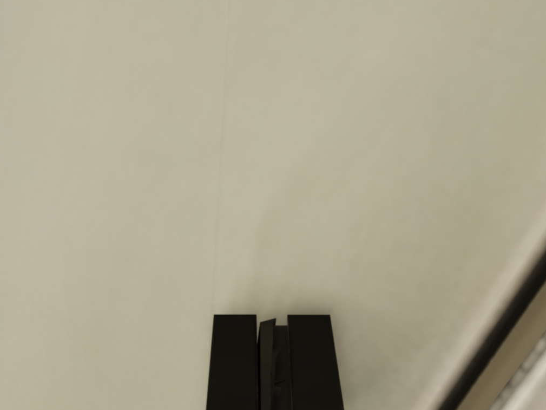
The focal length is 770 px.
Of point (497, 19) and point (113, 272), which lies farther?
point (113, 272)

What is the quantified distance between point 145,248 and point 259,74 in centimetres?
3.9

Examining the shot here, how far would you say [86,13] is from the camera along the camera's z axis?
0.12 metres

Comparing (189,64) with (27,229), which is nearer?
(189,64)

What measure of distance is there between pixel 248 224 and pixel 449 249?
0.03m

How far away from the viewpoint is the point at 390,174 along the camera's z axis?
0.364 feet

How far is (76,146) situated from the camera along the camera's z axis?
12.7cm

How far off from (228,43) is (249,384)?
48mm

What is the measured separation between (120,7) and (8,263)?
58 millimetres

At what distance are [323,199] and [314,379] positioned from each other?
2.7 centimetres

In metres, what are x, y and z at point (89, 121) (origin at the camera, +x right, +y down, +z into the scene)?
(-0.029, -0.013, 0.123)

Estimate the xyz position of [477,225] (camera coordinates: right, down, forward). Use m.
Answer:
(0.029, 0.003, 0.110)

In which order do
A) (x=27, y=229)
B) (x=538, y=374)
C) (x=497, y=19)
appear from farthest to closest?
1. (x=27, y=229)
2. (x=538, y=374)
3. (x=497, y=19)

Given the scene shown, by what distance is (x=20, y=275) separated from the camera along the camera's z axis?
0.14m

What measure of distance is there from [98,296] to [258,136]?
0.156ft

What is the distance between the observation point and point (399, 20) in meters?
0.10

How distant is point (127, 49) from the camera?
0.12 metres

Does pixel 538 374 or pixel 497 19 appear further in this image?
pixel 538 374

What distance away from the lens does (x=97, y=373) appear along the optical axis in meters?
0.15

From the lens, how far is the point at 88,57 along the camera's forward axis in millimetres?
118

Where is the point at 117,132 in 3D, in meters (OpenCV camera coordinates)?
(-0.025, -0.011, 0.123)

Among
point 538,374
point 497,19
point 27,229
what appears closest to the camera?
point 497,19

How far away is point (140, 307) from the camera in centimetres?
13.8
